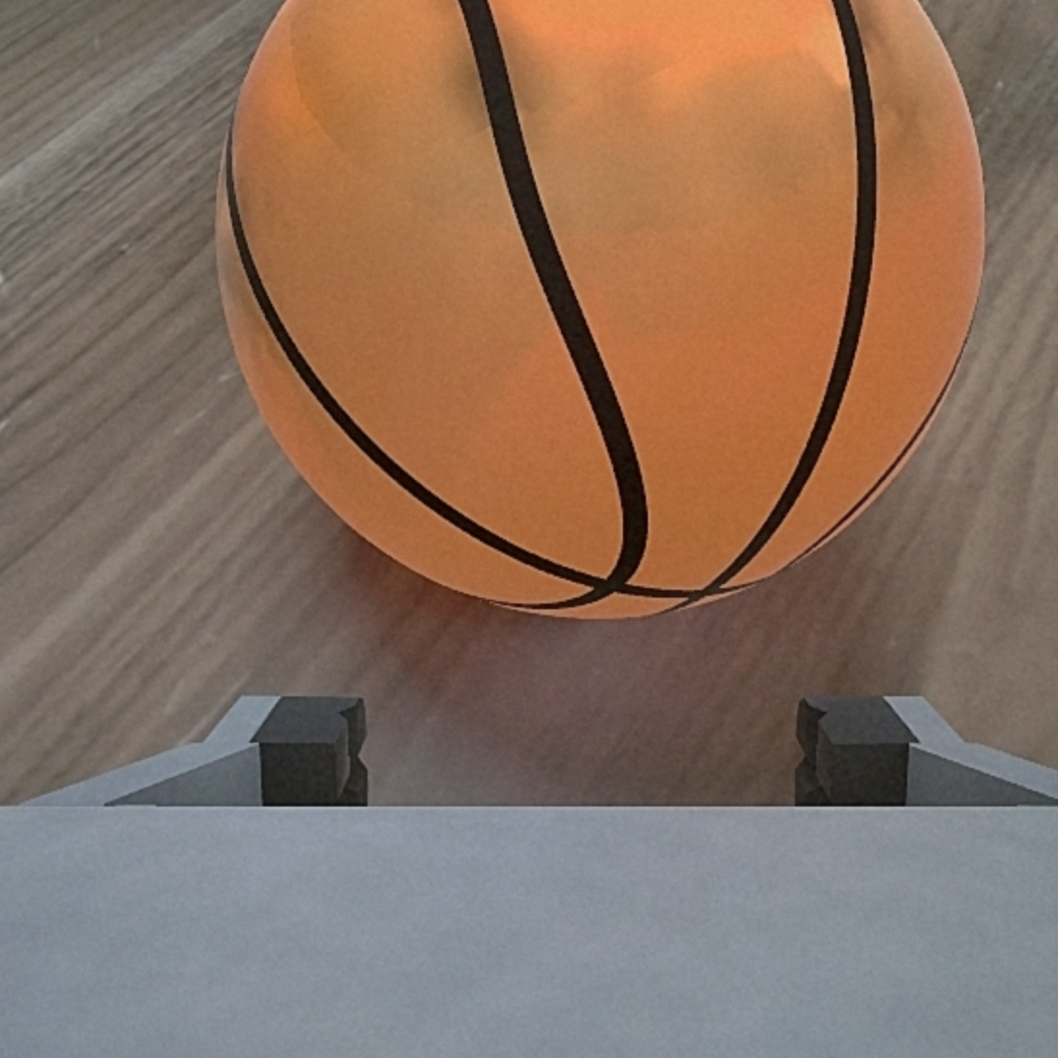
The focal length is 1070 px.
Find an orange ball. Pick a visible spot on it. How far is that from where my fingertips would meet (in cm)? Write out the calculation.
Where the fingertips would meet: at (581, 748), depth ≈ 13.5 cm
Orange ball: at (459, 242), depth ≈ 12.1 cm
Ahead = object depth − fingertip depth = 12.1 − 13.5 = -1.4 cm
Right of the fingertips ≈ -1.4 cm
Down from the fingertips ≈ -6.1 cm
Distance = √(ahead² + right² + down²) = √((-1.4)² + (-1.4)² + (-6.1)²) = 6.4 cm
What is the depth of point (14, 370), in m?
0.242
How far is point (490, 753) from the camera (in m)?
0.194
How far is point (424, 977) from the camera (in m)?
0.061
